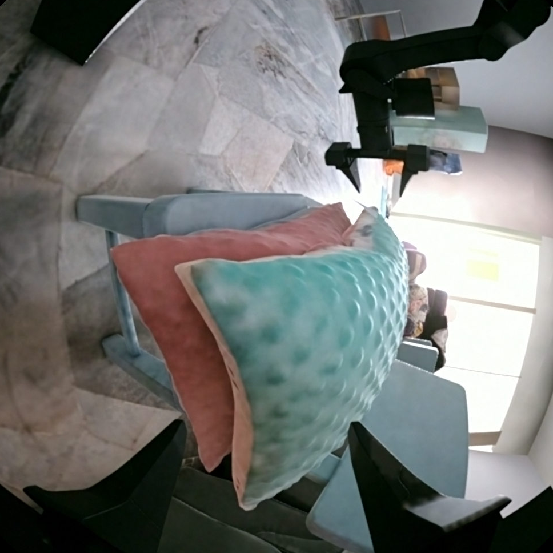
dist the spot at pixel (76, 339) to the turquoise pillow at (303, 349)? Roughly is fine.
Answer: 47 cm
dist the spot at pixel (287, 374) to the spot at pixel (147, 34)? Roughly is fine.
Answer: 67 cm
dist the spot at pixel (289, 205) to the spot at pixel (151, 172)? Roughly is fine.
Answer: 31 cm
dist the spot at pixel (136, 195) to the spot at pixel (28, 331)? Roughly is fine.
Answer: 33 cm
